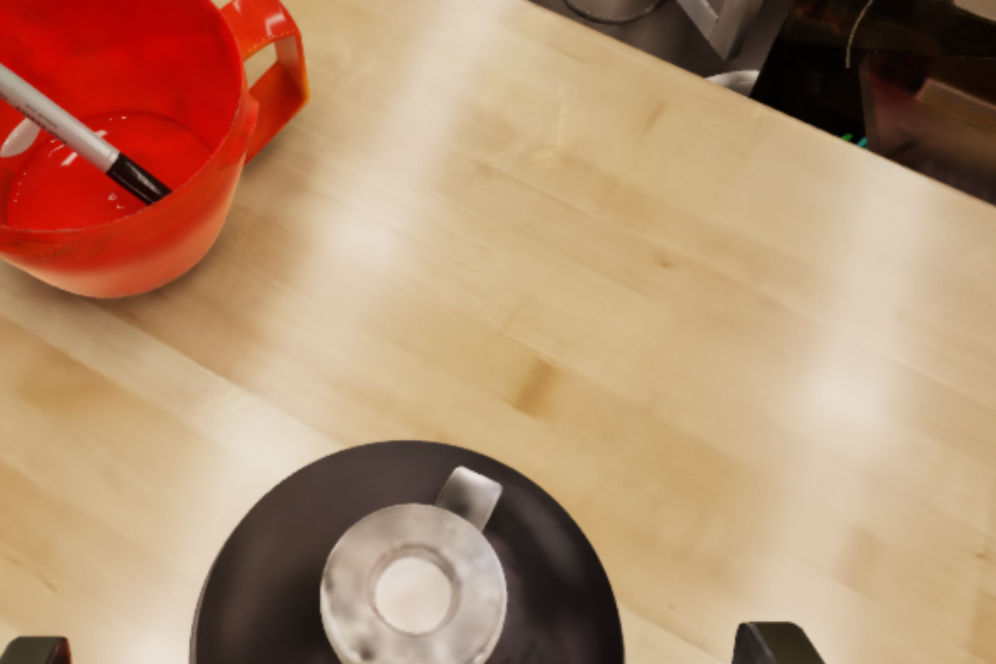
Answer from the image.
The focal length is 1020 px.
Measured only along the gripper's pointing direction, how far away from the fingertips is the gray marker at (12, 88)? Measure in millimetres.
The approach depth from the fingertips to the gray marker at (12, 88) is about 310mm.
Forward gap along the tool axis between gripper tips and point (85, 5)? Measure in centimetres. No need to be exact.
The fingertips would draw even with point (85, 5) after a forward move of 35cm.
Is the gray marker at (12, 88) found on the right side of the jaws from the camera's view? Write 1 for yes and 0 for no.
0
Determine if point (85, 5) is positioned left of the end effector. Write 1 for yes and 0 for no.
1
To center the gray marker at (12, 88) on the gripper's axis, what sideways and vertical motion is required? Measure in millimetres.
Aligning the claw with the gray marker at (12, 88) in the gripper frame takes 151mm to the left and 54mm up.
